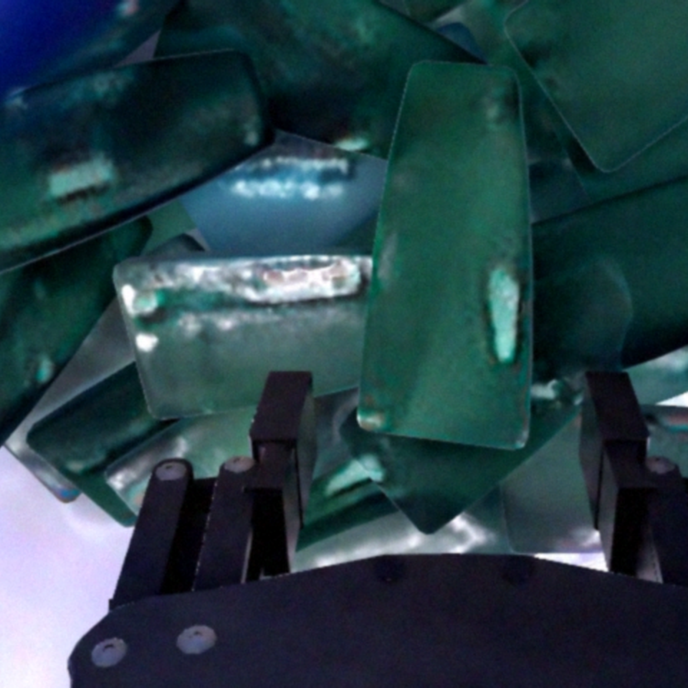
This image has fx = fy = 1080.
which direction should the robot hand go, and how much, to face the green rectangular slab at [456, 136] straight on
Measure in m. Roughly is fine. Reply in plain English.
Correction is 0.00 meters to the right and 0.04 meters up.

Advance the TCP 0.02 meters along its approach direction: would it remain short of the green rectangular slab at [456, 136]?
Yes.

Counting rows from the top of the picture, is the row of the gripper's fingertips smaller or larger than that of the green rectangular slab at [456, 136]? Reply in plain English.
The row number is larger for the gripper's fingertips.

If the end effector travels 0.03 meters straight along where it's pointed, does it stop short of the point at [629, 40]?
Yes.

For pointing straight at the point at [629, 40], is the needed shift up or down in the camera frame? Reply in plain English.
I'd say up.

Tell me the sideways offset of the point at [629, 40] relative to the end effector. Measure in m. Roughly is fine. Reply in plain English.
0.04 meters to the right to line up with the point at [629, 40].

